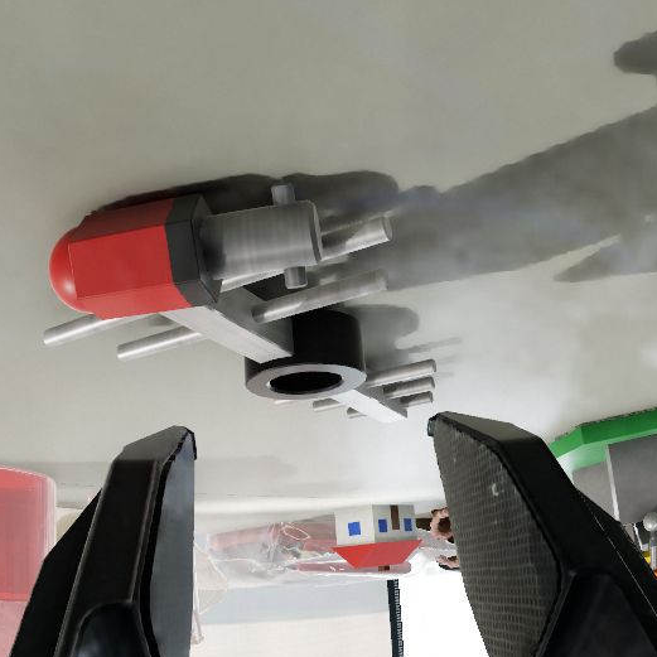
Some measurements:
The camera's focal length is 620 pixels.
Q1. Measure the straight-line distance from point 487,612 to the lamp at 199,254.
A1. approx. 63 mm

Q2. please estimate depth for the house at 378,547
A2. approx. 517 mm

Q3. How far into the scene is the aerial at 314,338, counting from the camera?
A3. approx. 123 mm

